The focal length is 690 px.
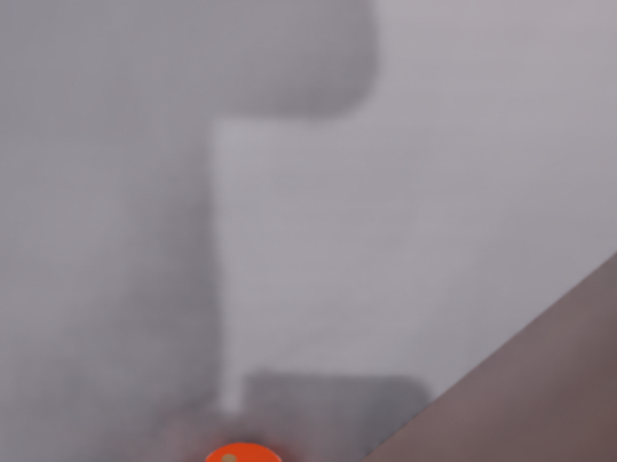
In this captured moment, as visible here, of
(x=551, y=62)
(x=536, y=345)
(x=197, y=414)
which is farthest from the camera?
(x=536, y=345)

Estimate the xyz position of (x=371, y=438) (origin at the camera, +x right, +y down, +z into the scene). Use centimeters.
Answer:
(1.0, 3.4, 11.2)

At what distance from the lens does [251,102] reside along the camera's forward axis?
0.09 meters

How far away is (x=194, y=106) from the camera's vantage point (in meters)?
0.09

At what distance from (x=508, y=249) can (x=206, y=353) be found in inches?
1.85

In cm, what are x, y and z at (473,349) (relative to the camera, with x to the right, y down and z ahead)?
(2.5, 1.8, 10.4)

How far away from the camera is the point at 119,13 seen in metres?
0.08

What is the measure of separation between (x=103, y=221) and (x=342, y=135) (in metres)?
0.04

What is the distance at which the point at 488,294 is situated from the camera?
100 millimetres

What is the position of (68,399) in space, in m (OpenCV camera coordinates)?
(-0.037, 0.026, 0.108)

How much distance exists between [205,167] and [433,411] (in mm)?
1020

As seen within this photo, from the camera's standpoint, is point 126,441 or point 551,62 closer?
point 551,62

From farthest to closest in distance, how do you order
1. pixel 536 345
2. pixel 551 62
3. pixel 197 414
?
pixel 536 345 > pixel 197 414 > pixel 551 62

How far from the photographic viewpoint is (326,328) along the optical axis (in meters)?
0.10

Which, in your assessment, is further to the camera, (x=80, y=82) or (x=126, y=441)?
(x=126, y=441)

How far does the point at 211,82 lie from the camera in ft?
0.29

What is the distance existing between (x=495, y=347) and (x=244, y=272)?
40 mm

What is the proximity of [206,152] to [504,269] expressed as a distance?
4.5cm

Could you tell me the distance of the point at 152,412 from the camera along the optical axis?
0.11 meters

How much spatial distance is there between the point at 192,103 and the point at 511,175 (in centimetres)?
4.3

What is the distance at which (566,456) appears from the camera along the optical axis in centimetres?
109.2

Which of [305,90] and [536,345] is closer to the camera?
[305,90]

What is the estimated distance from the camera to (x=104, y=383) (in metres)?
0.11
